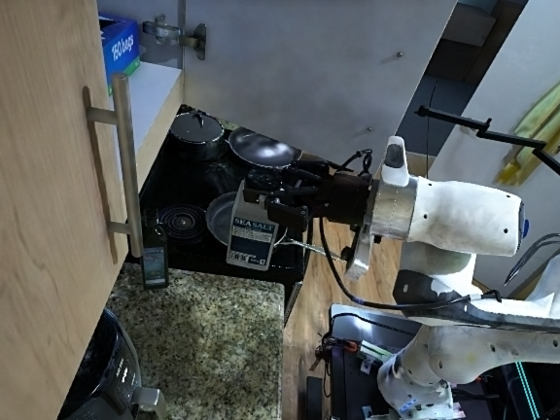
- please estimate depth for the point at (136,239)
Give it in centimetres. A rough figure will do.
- 38 centimetres
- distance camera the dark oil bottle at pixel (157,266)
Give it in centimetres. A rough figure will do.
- 102 centimetres
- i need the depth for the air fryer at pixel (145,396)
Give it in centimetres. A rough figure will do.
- 73 centimetres
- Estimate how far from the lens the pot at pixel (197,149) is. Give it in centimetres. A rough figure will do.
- 141 centimetres
